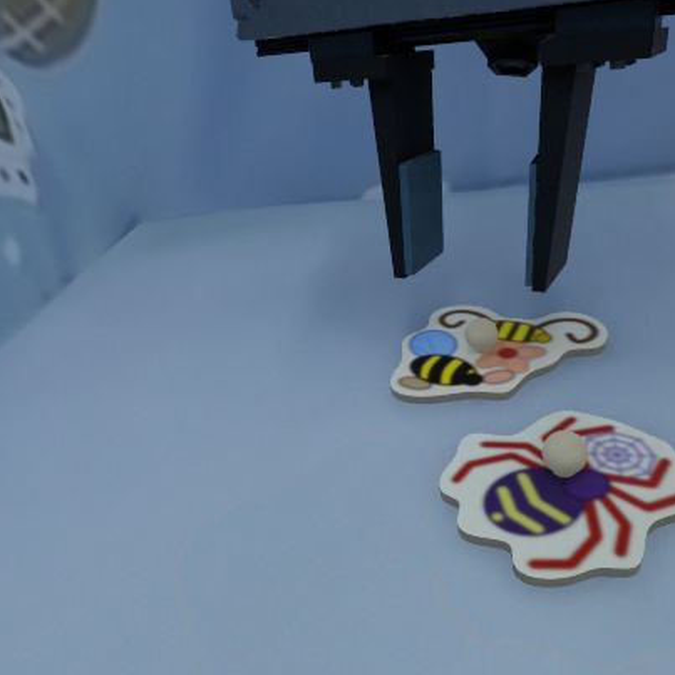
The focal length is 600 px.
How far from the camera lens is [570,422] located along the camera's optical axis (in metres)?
0.18

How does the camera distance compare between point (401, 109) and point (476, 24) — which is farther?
point (401, 109)

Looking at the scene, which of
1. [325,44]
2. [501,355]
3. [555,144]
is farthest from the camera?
[501,355]

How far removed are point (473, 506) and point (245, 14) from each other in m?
0.17

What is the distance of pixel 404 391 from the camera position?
0.693ft

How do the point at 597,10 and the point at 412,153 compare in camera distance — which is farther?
the point at 412,153

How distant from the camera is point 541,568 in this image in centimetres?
14.1

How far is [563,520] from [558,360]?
76 mm

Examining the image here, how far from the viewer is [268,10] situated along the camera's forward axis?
7.63 inches

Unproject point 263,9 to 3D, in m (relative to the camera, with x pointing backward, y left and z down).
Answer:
(-0.194, 0.023, -0.102)

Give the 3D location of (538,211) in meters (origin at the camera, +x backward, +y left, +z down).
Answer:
(-0.181, -0.061, -0.038)

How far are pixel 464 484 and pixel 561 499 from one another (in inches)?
1.04

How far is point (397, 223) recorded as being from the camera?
20.8 cm

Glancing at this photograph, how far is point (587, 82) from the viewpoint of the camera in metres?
0.18

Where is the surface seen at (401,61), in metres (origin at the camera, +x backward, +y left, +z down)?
(-0.191, -0.020, -0.086)

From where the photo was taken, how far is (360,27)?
0.19 meters

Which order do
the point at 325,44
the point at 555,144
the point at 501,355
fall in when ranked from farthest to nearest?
the point at 501,355 > the point at 325,44 > the point at 555,144

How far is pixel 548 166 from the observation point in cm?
17.4

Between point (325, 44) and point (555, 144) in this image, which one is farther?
point (325, 44)

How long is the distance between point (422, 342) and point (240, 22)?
12.7 centimetres

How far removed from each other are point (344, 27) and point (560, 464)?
0.14 meters

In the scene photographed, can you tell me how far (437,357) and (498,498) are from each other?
74 millimetres

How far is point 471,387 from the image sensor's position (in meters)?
0.21
